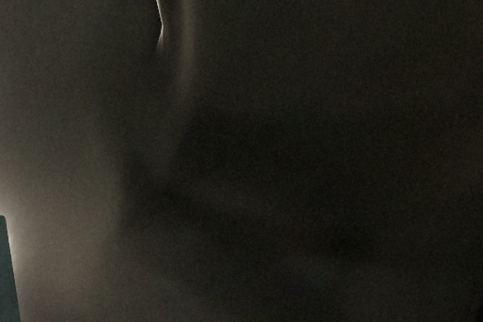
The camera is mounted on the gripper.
The along-axis distance from the fingertips to the surface at <200, 32> works out to 0.9 inches.
Along its own axes, the gripper should go toward the surface at <200, 32> by 0.4 inches left and 1.4 inches up.
For the TCP to aim directly at the surface at <294, 31>, the required in-plane correction is 0.1 inches right and 1.7 inches up.
